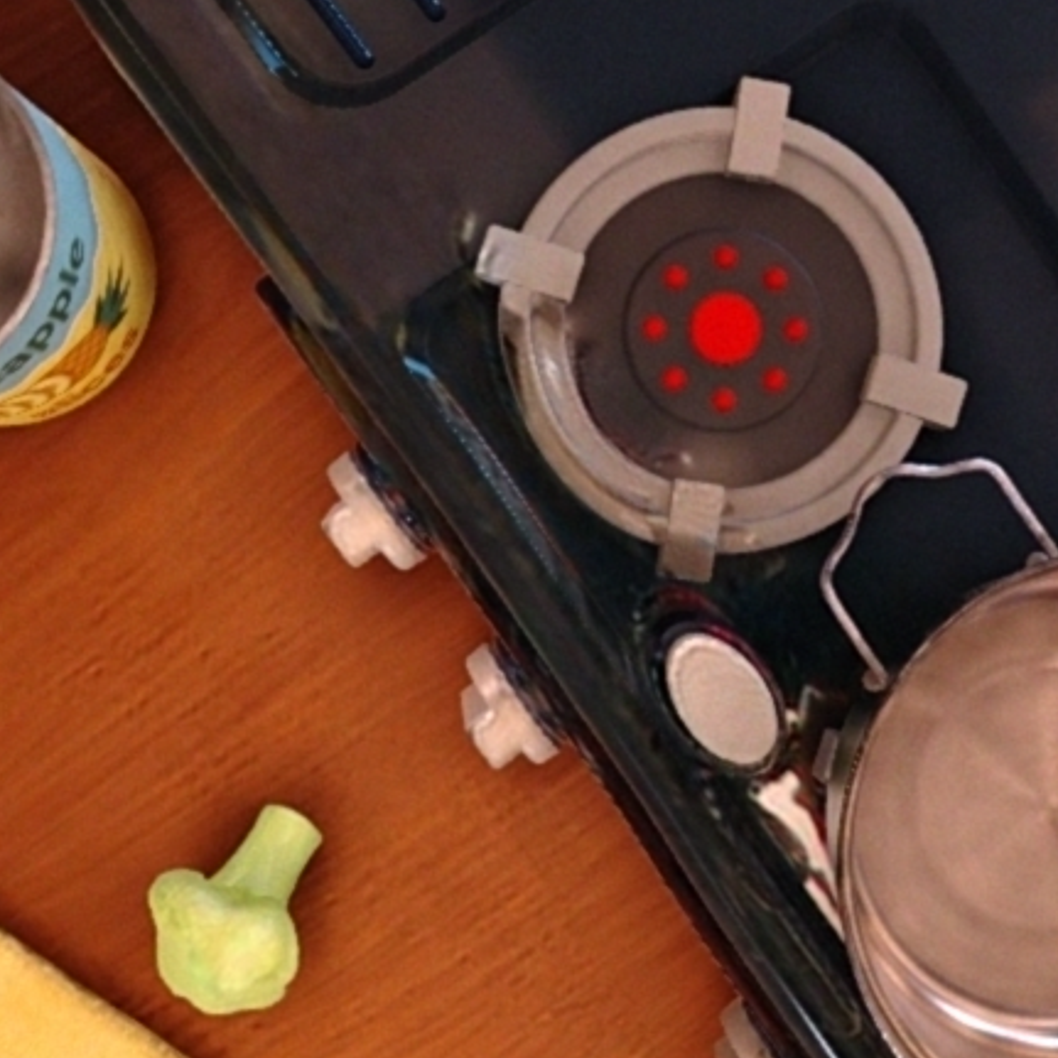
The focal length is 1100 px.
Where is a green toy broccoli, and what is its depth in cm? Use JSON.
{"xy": [234, 919], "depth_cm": 20.9}
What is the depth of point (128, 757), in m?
0.24
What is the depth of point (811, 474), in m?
0.20
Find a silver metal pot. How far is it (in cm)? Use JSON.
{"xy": [1000, 870], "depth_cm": 20.1}
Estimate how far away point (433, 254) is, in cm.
20.1
